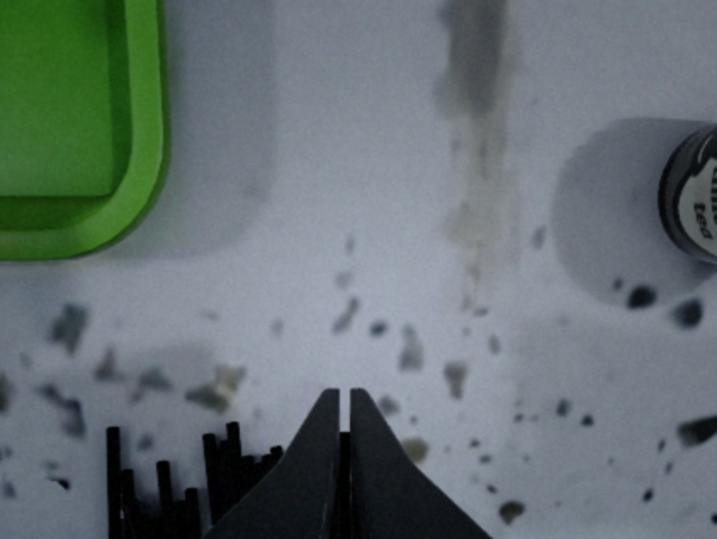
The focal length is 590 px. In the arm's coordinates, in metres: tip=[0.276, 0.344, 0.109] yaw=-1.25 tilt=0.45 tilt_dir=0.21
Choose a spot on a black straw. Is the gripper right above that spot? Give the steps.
Black straw: at (126, 493)
Going straight down, the gripper lands at: (329, 331)
Error right in the image ≈ -0.076 m
Error up in the image ≈ -0.060 m
Image right, in the arm's axes = (cos(yaw), sin(yaw)) = (cos(-1.25), sin(-1.25)) = (0.315, -0.949)
Image up, in the arm's axes = (-sin(yaw), cos(yaw)) = (0.949, 0.315)
Move = error right × image right + error up × image up = -0.076 × (0.315, -0.949) + (-0.060) × (0.949, 0.315) = (-0.081, 0.053) m
New position = tip + move = (0.276, 0.344) + (-0.081, 0.053) = (0.195, 0.397) m
Distance to move = √((-0.081)² + 0.053²) = 0.097 m
Lined up (within 0.02 m)? 0.097 ≥ 0.02, so no
